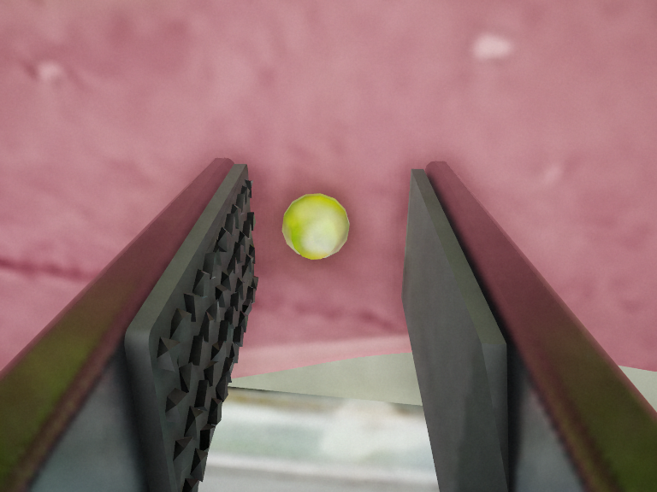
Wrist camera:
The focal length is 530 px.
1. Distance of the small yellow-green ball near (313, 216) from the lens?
approx. 9.5 cm
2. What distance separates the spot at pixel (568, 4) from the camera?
approx. 8.6 cm
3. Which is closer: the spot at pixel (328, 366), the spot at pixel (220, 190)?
the spot at pixel (220, 190)
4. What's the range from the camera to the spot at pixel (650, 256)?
approx. 10.5 cm
